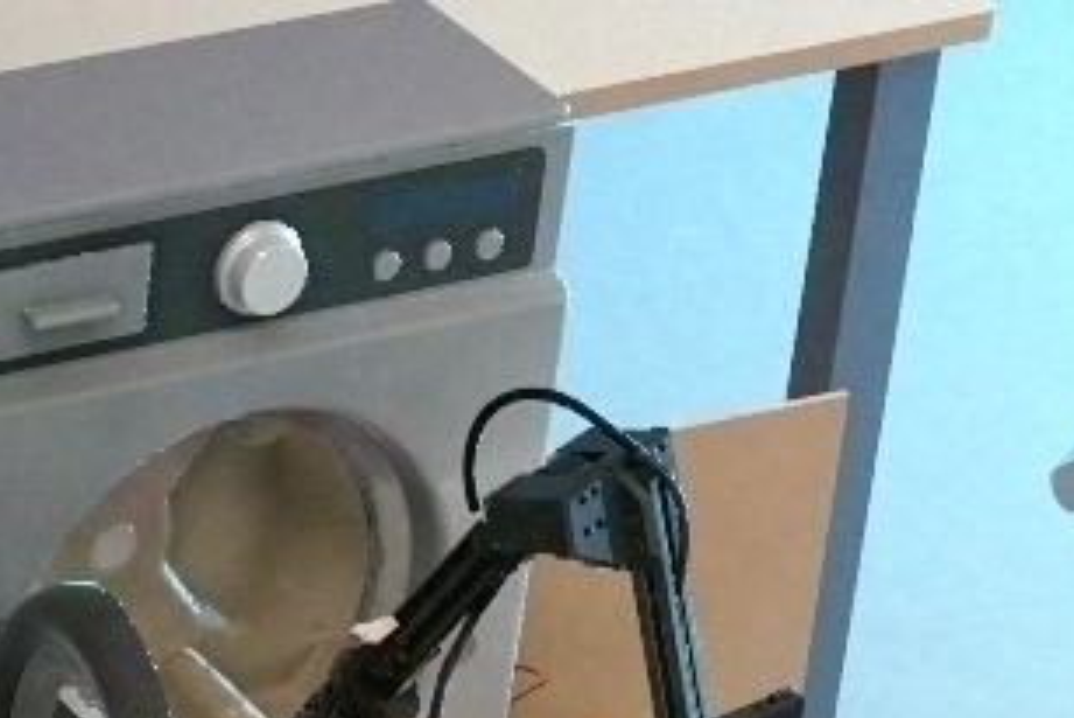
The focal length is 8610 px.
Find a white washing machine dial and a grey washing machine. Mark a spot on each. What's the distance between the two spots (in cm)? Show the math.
White washing machine dial: at (253, 267), depth ≈ 430.1 cm
Grey washing machine: at (190, 131), depth ≈ 432.5 cm
Offset in the image plane ≈ 7.7 cm
Depth offset = 432.5 - 430.1 = 2.4 cm
Straight-line distance = sqrt(offset in the image plane^2 + depth offset^2) = sqrt(7.7^2 + 2.4^2) = 8.1 cm
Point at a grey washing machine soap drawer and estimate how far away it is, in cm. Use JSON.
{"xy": [57, 288], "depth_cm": 425.3}
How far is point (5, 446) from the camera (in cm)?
426.8
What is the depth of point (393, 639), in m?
4.304
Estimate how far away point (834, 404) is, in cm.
487.7
